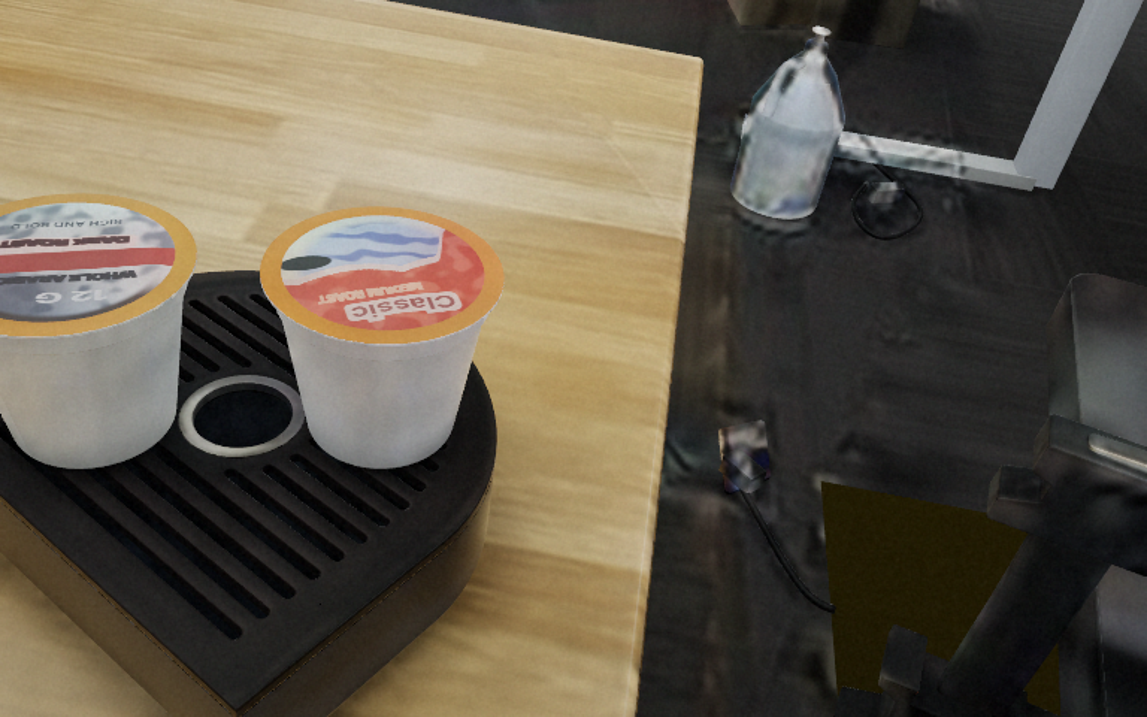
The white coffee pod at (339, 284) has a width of 46 millimetres.
